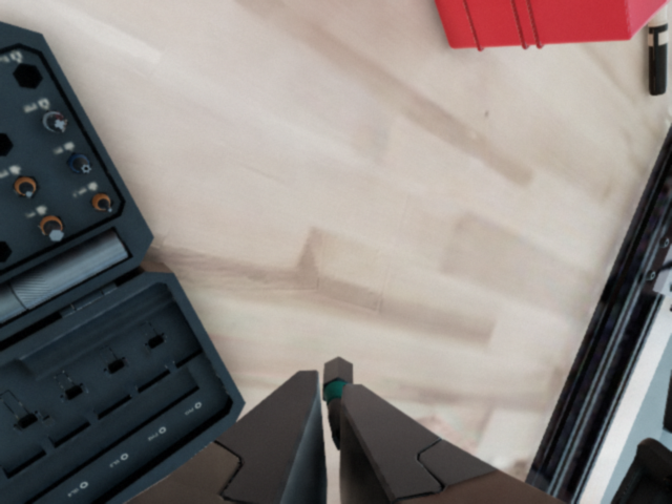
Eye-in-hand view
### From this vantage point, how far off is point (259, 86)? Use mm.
around 218mm

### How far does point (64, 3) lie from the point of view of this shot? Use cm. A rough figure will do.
around 17cm

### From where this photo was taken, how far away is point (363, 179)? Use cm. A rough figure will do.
around 26cm

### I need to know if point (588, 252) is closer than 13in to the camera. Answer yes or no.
no

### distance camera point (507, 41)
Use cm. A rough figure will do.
around 24cm

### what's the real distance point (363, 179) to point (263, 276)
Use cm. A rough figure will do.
around 7cm

